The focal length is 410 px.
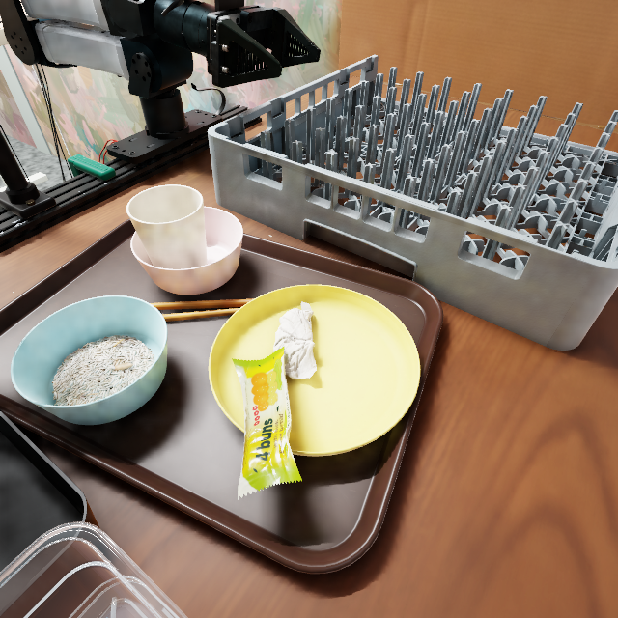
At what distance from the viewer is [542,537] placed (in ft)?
0.939

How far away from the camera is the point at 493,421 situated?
35.0cm

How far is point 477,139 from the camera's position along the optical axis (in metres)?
0.641

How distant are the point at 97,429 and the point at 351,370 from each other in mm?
221

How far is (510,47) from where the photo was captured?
2.666ft

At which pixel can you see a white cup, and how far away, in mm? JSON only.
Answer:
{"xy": [160, 225], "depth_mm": 391}

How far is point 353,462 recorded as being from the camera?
318mm

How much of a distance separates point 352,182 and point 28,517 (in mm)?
400

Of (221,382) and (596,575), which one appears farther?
(221,382)

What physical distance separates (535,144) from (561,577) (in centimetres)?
67.4

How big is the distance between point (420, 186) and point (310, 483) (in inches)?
14.73

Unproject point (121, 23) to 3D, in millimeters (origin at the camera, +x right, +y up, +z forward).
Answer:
(-249, 379, 544)

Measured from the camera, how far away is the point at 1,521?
28.6 centimetres

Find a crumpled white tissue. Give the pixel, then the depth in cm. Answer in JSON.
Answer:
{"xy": [300, 351], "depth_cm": 37.2}

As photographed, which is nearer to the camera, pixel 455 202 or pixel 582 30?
pixel 455 202

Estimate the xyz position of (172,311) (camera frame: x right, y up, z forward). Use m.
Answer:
(-0.144, -0.003, 0.432)

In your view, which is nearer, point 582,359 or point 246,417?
point 246,417

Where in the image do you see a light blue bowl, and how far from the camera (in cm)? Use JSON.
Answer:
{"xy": [82, 327], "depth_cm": 38.2}

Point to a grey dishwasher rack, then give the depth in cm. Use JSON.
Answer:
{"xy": [580, 288], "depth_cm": 35.7}

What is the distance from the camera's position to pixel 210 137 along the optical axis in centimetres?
52.2

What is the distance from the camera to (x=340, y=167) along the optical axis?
635 millimetres
